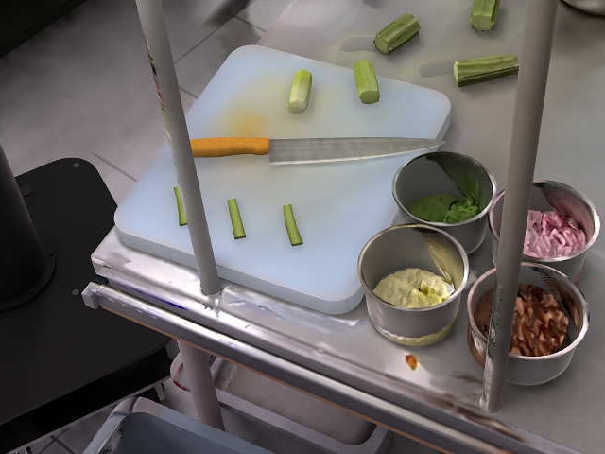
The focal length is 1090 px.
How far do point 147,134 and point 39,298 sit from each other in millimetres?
875

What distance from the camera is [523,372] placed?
3.953 ft

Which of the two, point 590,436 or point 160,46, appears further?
point 590,436

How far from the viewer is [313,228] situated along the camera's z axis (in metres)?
1.383

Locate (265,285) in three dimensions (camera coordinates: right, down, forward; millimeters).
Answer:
(-46, 72, 1344)

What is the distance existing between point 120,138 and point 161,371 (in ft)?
3.126

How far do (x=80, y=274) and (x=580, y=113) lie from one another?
0.963 meters

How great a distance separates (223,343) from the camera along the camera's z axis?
4.321 feet

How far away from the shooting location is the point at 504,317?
42.89 inches

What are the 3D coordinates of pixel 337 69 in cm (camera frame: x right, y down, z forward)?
(5.1, -22.8, 157.2)

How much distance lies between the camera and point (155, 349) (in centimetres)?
188.8

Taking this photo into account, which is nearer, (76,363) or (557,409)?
(557,409)

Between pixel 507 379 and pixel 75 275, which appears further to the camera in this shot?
pixel 75 275

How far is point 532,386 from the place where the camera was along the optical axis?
4.102ft

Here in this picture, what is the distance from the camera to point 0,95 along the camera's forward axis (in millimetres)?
2899

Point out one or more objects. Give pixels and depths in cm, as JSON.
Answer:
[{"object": "steel container", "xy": [436, 177], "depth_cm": 140.6}, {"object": "knife", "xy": [288, 154], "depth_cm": 145.6}, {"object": "green gourd segment", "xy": [505, 66], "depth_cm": 156.0}]

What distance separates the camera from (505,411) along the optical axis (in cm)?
123.2

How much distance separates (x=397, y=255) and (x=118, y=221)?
1.201 ft
